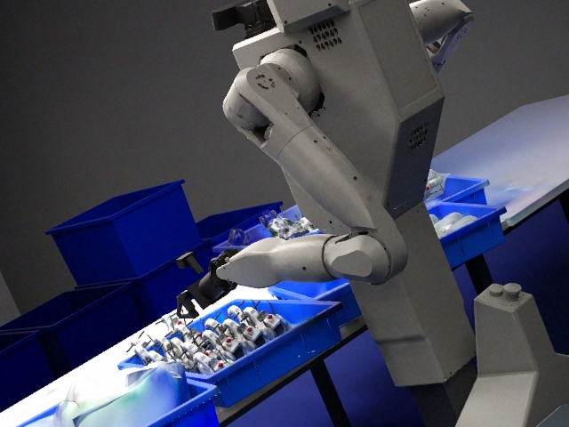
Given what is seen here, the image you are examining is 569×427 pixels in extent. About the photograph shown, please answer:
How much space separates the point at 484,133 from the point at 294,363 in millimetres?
2206

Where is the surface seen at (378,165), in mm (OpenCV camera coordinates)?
(203, -103, 2725)

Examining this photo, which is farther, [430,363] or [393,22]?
[430,363]

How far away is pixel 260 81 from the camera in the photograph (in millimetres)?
2665

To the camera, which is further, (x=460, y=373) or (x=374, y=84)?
(x=460, y=373)

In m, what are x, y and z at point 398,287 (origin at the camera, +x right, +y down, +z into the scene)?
(0.257, 0.167, 2.827)

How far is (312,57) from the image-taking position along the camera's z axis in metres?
2.723

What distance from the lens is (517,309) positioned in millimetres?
2718

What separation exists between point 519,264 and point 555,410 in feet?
8.957

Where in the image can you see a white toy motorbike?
[209,362]

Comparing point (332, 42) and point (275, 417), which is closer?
point (332, 42)

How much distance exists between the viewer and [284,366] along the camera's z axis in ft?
9.309

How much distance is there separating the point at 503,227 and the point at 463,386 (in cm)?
60.7

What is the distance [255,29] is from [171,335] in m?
0.854

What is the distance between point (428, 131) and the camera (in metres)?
2.775

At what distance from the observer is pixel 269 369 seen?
2.817 m

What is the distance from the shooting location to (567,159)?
12.442 ft

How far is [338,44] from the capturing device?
2.664 m
